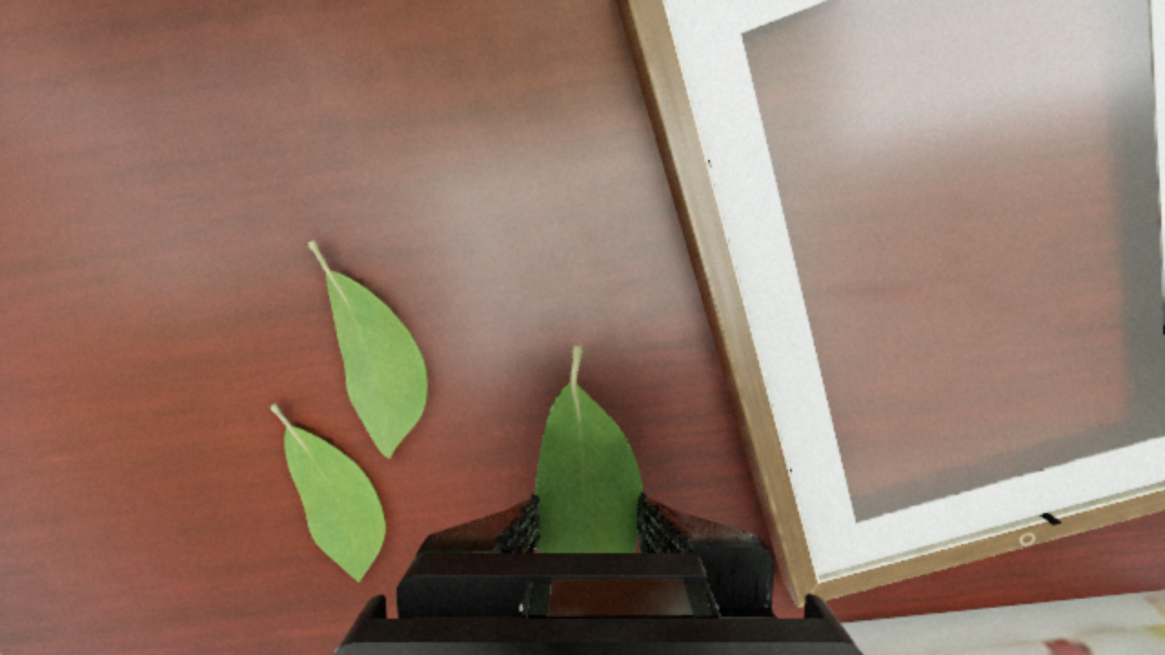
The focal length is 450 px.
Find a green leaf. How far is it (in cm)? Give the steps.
Pixel: (601, 470)
Edges: (541, 449), (631, 449)
Apparent size = 631 - 541 = 90 px
Real size: about 3.6 cm
Distance from the camera = focal length * real size / apparent size = 450 * 3.6 / 90 = 18.0 cm
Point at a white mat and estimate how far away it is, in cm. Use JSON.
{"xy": [758, 253], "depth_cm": 19.8}
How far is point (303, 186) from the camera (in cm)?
21.3
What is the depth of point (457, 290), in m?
0.224
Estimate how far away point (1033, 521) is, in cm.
22.7
